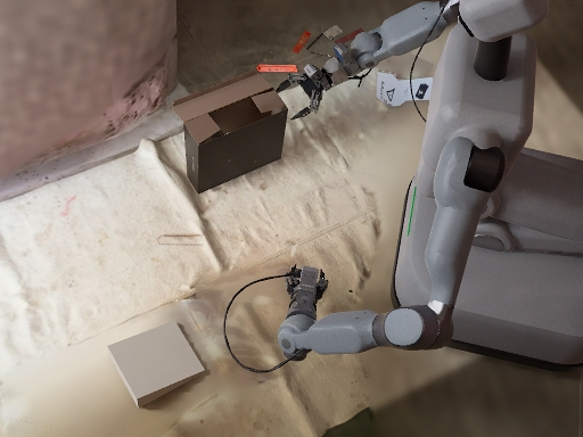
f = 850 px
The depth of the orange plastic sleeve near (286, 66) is 2.79 meters.
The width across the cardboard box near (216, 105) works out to 0.31 meters.
